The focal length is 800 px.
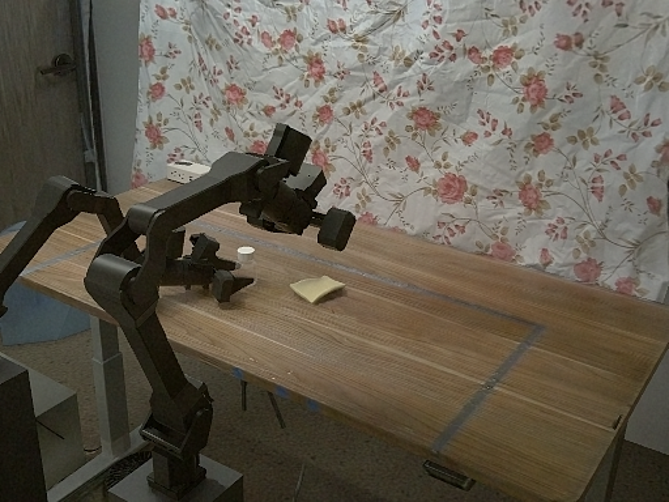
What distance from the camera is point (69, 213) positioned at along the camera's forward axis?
1441mm

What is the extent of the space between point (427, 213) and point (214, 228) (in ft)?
1.80

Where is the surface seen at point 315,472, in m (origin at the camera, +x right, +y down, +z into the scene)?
(-0.060, 0.698, 2.525)

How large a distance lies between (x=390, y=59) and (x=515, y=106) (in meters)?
0.35

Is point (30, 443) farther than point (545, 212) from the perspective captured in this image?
No

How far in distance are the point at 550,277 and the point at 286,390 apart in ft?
2.48

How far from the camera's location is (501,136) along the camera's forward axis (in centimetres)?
185.4

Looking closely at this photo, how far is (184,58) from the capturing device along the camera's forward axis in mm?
2350

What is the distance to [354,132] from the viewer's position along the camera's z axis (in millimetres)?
2089

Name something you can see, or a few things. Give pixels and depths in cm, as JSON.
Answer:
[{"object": "yellow sponge", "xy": [302, 289], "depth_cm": 174.4}]

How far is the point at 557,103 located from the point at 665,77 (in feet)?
0.75

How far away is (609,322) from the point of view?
1.68 m

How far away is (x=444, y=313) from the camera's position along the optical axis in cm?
169.1

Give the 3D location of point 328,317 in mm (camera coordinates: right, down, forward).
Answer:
(-12, 137, 1661)

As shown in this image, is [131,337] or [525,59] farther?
[525,59]

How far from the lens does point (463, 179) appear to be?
194.0cm

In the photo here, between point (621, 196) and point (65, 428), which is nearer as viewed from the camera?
point (621, 196)

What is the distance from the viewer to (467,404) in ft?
4.57
